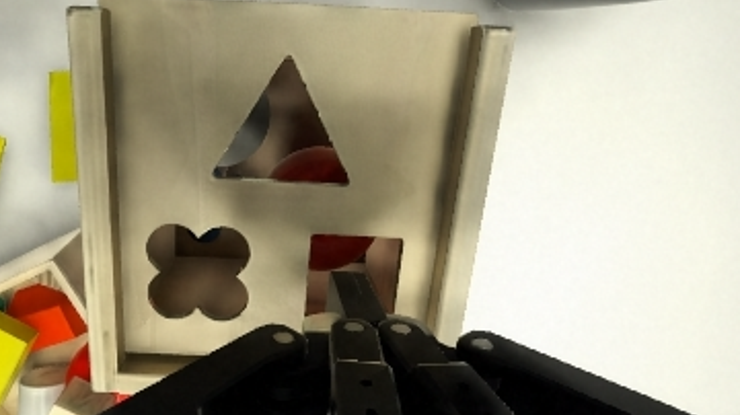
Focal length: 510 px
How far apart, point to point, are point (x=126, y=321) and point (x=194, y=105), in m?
About 0.088 meters.
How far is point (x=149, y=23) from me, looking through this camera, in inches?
Roughly 6.3 inches.
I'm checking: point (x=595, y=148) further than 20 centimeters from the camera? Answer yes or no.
Yes
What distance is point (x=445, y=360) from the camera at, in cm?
The depth is 11.8 centimeters.
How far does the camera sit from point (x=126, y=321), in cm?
Depth: 18.3 centimeters.
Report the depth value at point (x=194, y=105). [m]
0.169 meters.
